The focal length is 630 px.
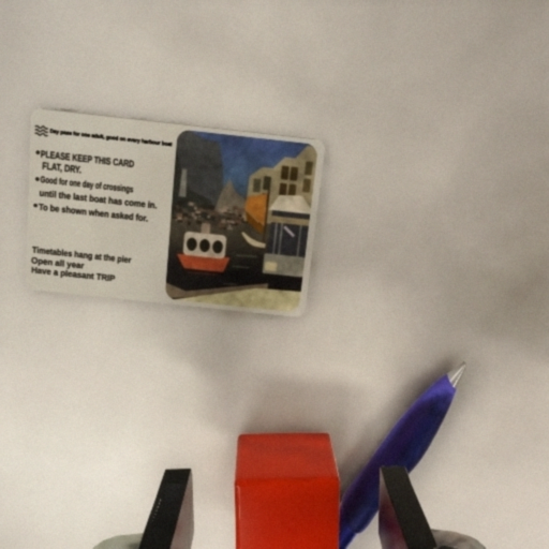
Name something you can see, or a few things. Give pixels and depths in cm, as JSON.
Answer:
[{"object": "purple pen", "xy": [425, 426], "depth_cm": 19.3}, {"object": "small picture card", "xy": [133, 221], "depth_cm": 18.9}]

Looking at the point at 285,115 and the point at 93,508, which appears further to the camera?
the point at 93,508

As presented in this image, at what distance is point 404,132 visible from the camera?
0.609 ft

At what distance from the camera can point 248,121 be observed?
0.185 m

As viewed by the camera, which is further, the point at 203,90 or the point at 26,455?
the point at 26,455

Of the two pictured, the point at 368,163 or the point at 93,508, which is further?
the point at 93,508

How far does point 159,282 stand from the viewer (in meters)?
0.193

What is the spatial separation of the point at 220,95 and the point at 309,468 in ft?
0.362

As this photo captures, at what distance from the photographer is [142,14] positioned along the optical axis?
0.179 metres

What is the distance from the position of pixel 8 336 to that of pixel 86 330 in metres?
0.025

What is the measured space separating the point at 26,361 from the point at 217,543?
0.087 meters

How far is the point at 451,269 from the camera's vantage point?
0.194 metres

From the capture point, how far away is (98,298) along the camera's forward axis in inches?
7.68

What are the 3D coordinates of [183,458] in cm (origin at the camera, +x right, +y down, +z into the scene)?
(-3.0, 6.0, 20.6)

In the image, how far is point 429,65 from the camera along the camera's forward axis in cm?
18.2

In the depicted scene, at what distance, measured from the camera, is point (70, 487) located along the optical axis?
0.208 m

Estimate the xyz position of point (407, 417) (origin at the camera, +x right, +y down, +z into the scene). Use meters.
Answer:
(0.042, 0.045, 0.198)
